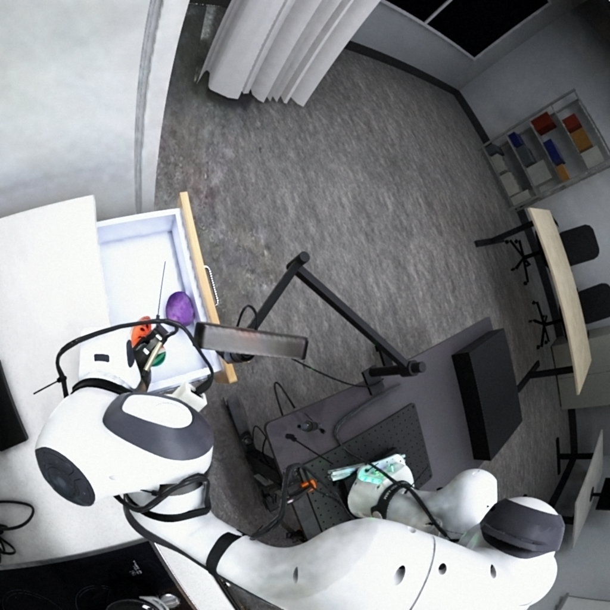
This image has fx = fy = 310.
1. the depth at the purple toy at (181, 313)?
About 66.7cm
2. the depth at the black pot at (137, 588)?
About 35.2cm
3. the depth at the spot at pixel (96, 198)?
About 63.8cm
4. the depth at the spot at pixel (181, 498)?
About 24.7cm
5. the depth at the spot at pixel (263, 410)?
About 148.3cm
6. the depth at the spot at pixel (282, 384)?
About 156.4cm
7. Please tell me the depth of the spot at pixel (271, 81) as seen from the camera.
About 173.7cm
